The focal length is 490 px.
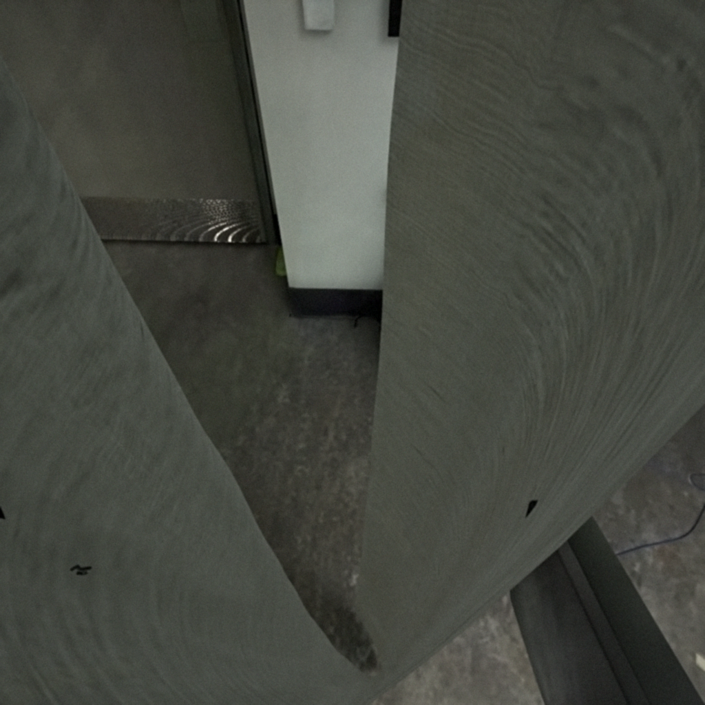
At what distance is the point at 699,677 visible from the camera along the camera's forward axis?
1.198 m

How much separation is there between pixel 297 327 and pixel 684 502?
1.353 m

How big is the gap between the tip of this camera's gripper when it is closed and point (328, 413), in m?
1.543

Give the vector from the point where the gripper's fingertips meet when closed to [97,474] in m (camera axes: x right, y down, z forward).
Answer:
(-0.037, -0.002, 0.012)

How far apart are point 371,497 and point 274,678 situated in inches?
9.04

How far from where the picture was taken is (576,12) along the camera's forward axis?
87mm

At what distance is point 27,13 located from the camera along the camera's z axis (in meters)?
1.398

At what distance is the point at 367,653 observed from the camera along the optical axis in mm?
1226

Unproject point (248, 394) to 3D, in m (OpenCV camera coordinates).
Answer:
(-0.351, 0.143, 1.654)

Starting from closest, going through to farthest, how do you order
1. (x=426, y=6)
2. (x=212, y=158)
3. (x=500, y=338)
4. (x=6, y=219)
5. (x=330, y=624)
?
(x=6, y=219) → (x=426, y=6) → (x=500, y=338) → (x=330, y=624) → (x=212, y=158)

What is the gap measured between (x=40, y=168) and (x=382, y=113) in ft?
4.144

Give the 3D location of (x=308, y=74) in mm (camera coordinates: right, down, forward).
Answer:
(-101, -643, 1129)

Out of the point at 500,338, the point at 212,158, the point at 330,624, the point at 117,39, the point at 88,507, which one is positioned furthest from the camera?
the point at 212,158

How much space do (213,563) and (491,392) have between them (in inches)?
4.38

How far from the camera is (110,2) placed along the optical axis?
1369mm

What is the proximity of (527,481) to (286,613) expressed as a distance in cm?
25.6

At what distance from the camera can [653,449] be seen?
16mm

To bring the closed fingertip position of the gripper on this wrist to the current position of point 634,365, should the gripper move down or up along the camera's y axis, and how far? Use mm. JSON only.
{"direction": "up", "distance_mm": 24}

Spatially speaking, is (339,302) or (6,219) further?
(339,302)

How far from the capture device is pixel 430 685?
46.78 inches

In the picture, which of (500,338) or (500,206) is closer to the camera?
(500,206)

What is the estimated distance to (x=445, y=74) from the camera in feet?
0.389

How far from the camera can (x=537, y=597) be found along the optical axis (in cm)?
6.6

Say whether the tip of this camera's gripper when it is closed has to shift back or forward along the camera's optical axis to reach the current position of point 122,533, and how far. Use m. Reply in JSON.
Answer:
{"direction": "forward", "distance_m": 0.023}

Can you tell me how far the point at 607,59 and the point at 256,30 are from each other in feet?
3.959

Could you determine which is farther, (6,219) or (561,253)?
(561,253)

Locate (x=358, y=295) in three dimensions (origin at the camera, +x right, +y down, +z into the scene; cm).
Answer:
(2.1, -20.3, 174.8)
